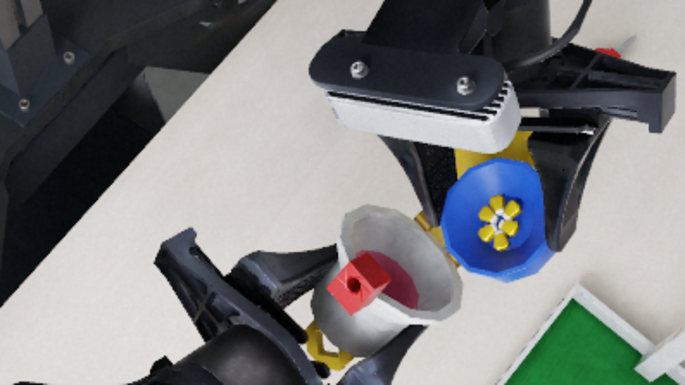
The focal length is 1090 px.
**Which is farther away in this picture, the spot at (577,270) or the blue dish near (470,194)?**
The spot at (577,270)

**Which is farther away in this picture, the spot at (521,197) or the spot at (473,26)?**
The spot at (521,197)

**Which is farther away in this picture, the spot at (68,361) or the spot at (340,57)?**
The spot at (68,361)

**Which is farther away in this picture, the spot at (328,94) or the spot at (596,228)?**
The spot at (596,228)

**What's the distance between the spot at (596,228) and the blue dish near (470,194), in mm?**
About 354 millimeters

